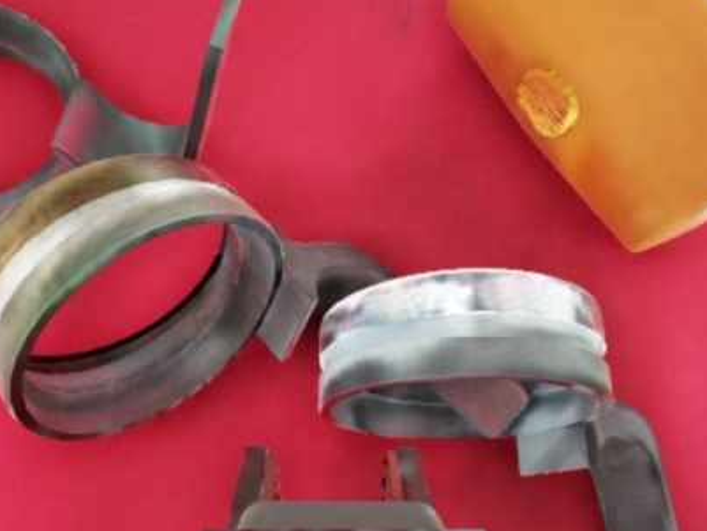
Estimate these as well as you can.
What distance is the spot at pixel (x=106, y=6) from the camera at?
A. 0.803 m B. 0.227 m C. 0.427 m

B.

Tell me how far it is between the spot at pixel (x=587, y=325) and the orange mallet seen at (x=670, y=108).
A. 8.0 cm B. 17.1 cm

A.

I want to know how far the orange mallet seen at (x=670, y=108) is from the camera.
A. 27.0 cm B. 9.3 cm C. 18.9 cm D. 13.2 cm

C.

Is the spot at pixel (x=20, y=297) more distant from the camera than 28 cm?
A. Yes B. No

B.

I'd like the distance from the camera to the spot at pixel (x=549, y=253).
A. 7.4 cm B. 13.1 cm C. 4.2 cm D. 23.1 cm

D.

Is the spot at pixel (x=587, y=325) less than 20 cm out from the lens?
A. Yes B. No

A.

